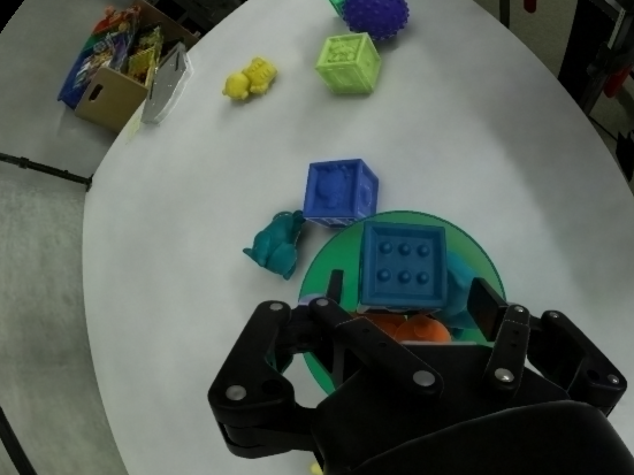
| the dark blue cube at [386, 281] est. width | 2 in |
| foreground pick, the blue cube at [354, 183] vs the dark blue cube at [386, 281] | The dark blue cube |
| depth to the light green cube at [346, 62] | 10 in |
